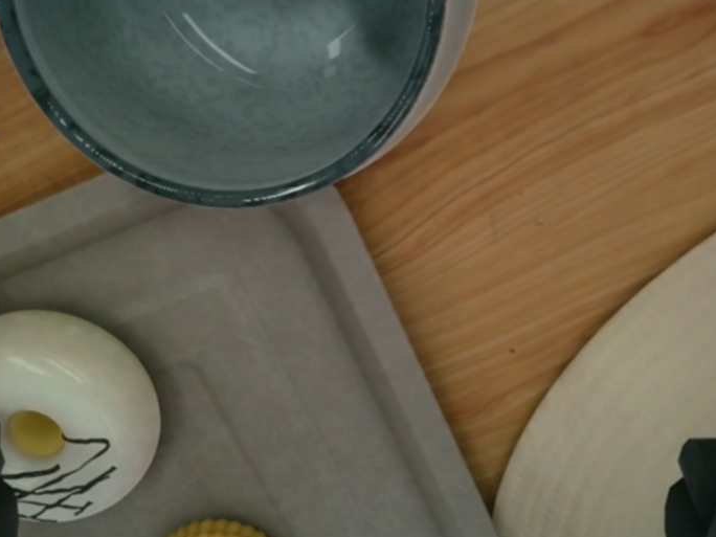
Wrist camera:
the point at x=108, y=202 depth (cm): 27
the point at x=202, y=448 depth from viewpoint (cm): 31
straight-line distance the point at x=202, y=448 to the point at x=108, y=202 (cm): 9
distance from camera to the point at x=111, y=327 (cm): 29
